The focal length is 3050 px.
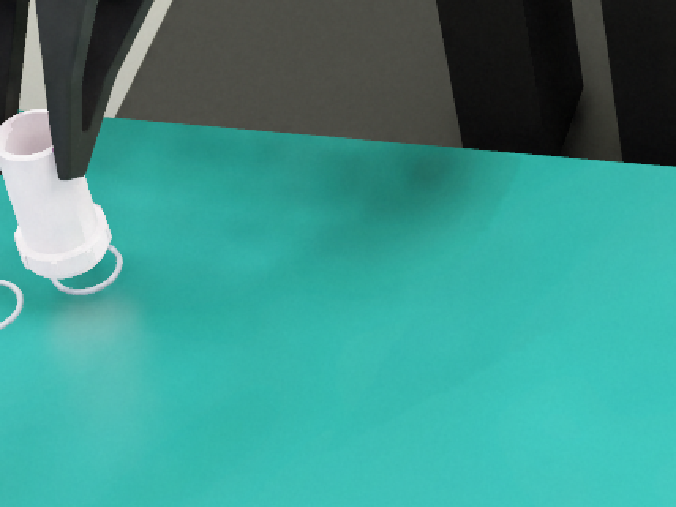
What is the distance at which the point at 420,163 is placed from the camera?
1006 millimetres

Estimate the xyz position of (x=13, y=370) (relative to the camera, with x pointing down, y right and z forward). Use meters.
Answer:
(0.037, -0.103, 0.968)

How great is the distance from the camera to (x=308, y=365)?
0.949m

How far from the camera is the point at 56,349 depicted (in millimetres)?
972

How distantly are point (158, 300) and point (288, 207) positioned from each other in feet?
0.182

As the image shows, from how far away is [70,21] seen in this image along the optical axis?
35.86 inches

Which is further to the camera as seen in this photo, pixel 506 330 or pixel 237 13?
pixel 237 13

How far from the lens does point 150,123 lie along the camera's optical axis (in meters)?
1.042

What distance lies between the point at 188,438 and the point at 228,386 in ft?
0.076

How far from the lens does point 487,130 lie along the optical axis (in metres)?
1.736

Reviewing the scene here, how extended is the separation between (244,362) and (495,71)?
768mm

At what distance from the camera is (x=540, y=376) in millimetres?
930

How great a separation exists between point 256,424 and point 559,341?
0.096 meters

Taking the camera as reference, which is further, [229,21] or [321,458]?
[229,21]

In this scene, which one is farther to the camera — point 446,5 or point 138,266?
point 446,5

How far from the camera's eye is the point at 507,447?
2.990 feet

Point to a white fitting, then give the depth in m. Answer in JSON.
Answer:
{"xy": [75, 234], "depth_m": 0.961}

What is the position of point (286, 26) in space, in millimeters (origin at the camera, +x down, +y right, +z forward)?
(-141, -32, 1886)
